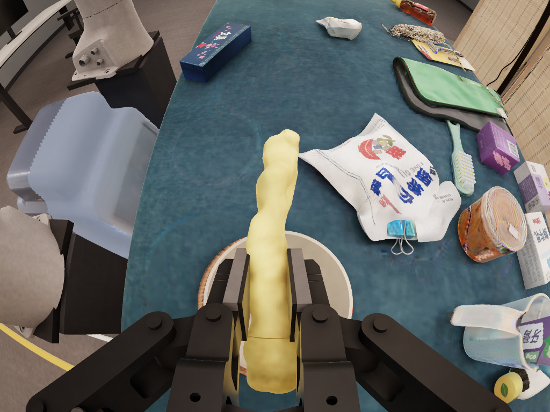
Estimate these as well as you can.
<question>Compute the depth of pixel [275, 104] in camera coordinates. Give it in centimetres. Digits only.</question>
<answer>35.2</answer>
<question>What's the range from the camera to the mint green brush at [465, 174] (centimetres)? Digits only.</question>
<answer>28.3</answer>
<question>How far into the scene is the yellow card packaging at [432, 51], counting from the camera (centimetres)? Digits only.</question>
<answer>45.0</answer>
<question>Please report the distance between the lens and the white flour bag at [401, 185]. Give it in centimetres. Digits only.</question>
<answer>24.7</answer>
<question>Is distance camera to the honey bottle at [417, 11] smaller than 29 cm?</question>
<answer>Nope</answer>
